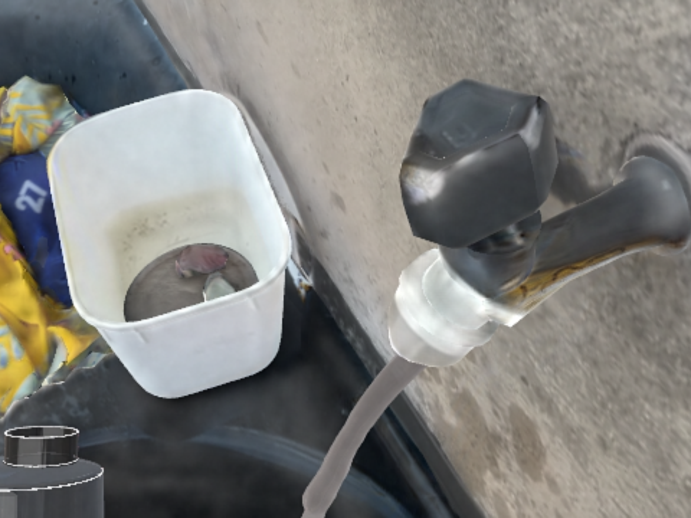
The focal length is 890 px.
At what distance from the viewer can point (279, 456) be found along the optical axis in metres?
0.566

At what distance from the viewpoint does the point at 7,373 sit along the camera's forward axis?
26.61 inches

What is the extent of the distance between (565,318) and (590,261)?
81 mm

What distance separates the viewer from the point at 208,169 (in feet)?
2.065

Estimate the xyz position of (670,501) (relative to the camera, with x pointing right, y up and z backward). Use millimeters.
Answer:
(97, -73, -271)

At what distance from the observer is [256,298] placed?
49.5 centimetres

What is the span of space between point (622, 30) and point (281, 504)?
43.3 cm

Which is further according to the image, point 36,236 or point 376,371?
point 36,236

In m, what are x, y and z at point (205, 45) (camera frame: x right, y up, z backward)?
(-0.100, 0.152, -0.625)

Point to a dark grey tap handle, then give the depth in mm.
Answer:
(470, 193), 167 mm

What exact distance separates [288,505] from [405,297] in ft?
1.287

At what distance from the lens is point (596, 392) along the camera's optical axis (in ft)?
0.937

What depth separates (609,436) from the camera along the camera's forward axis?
292 millimetres

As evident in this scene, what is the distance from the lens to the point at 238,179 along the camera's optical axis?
2.001ft

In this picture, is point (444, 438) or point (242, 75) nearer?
point (444, 438)

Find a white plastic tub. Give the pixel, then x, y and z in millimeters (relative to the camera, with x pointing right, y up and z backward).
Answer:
[115,199], at (-164, 43, -624)

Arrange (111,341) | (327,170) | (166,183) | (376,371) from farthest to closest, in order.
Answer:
(166,183) > (376,371) > (111,341) > (327,170)

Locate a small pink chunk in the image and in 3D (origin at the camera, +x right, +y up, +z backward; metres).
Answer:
[193,262], at (-0.105, -0.002, -0.610)

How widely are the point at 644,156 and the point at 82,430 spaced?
45.7cm

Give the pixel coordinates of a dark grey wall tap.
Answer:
[652,213]

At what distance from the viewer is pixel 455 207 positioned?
0.169 metres
